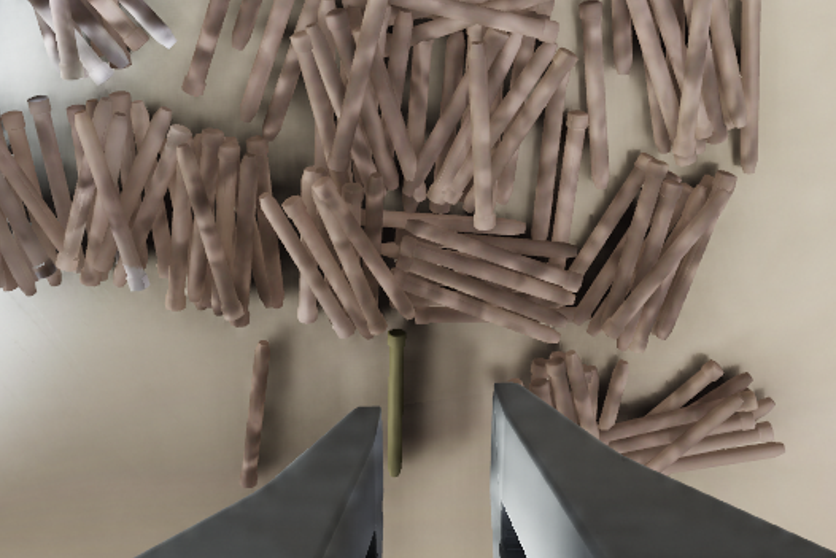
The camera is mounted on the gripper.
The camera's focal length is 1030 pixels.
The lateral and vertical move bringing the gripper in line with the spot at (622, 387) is 0.9 in right and 0.2 in up.
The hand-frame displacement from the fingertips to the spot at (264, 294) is 0.8 in left, 0.6 in up and 0.2 in forward.
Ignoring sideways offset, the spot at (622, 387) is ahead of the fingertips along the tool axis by 0.2 in.
